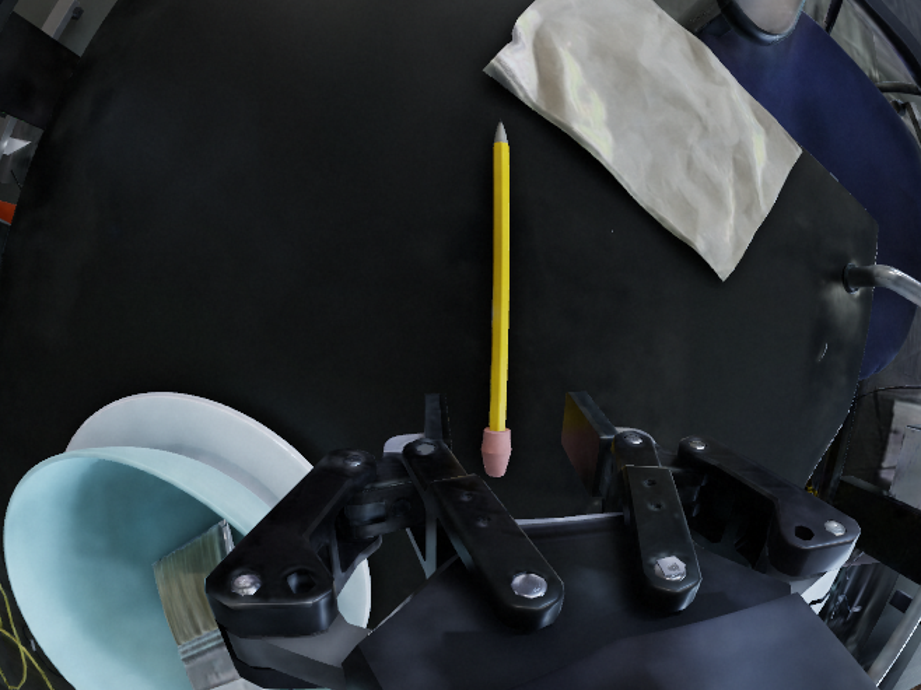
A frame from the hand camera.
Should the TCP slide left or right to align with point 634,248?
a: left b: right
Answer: b
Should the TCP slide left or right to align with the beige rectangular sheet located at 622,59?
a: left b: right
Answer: b
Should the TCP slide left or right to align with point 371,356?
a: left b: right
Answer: a
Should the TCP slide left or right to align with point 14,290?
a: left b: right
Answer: a
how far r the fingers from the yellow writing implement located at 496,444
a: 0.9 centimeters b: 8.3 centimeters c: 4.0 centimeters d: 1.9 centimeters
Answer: c
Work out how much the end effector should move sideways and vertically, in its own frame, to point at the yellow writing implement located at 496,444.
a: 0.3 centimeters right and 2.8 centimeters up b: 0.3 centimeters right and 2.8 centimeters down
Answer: b
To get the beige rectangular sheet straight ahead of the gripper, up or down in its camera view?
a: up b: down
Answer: a
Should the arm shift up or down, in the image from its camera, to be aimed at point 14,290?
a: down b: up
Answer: b
